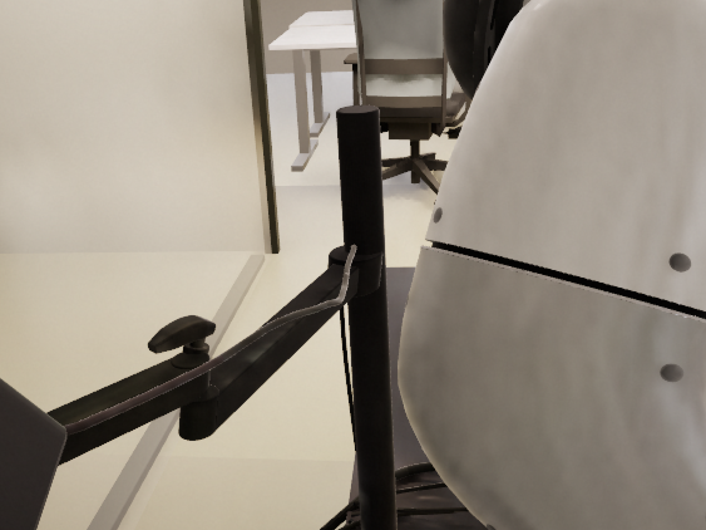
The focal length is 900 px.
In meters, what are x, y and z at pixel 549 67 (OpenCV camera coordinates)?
(0.064, -0.064, 0.293)

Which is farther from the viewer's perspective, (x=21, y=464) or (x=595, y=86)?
(x=595, y=86)

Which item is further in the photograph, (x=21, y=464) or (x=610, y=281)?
(x=610, y=281)

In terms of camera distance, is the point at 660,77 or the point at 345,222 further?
the point at 345,222

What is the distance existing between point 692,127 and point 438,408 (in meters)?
0.12

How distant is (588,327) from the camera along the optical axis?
27.7 centimetres

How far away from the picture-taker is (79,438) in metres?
0.48

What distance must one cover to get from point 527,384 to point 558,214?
0.05m

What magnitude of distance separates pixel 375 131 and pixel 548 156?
0.44 m

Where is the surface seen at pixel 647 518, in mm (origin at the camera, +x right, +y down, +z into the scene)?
(89, 76, 274)

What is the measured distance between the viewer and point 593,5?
0.29 metres

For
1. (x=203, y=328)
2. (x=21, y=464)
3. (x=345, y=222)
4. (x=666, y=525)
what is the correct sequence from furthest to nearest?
1. (x=345, y=222)
2. (x=203, y=328)
3. (x=666, y=525)
4. (x=21, y=464)

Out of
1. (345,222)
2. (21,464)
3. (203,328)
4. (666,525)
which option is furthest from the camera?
(345,222)

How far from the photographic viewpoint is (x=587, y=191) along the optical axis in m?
0.28

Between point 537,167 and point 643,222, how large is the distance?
37 mm

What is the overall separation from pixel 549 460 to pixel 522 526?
0.99 inches

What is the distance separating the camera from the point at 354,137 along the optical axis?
712 mm

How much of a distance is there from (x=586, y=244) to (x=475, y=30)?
0.452 feet

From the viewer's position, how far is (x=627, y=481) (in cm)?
27.5

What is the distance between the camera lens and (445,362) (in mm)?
298

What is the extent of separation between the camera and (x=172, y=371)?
1.718ft

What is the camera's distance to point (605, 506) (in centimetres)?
27.6

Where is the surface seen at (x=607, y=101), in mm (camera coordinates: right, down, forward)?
(79, -51, 282)
